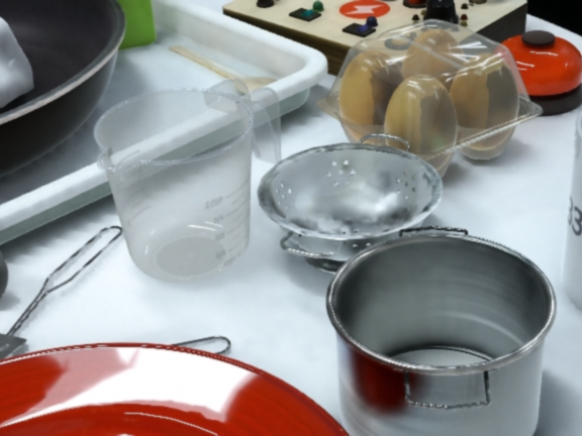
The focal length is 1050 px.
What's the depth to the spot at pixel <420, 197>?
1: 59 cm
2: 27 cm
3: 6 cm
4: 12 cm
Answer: 1
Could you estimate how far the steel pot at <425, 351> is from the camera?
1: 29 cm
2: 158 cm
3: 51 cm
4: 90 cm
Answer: 3
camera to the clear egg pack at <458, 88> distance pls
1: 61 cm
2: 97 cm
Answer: 1
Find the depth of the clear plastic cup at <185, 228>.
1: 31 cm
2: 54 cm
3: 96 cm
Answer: 2
